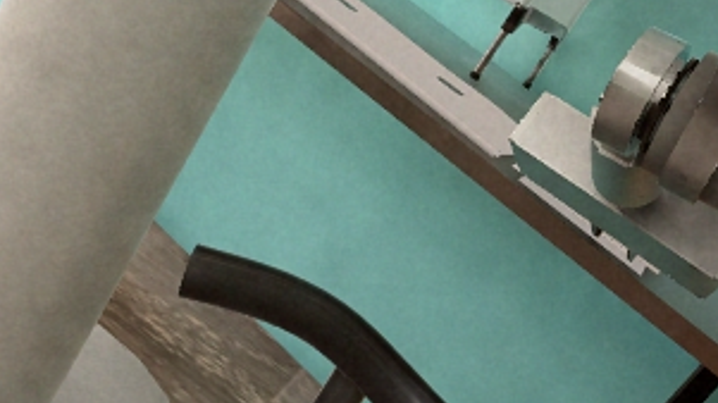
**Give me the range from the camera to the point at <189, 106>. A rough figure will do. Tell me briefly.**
Somewhere near 50 centimetres.

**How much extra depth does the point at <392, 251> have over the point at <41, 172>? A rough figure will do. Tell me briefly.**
Estimated 89 centimetres.

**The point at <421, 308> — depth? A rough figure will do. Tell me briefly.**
Somewhere near 136 centimetres.

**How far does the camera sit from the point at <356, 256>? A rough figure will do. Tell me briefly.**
I'd estimate 142 centimetres.

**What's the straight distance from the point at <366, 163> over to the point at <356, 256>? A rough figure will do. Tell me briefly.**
Looks like 20 centimetres.

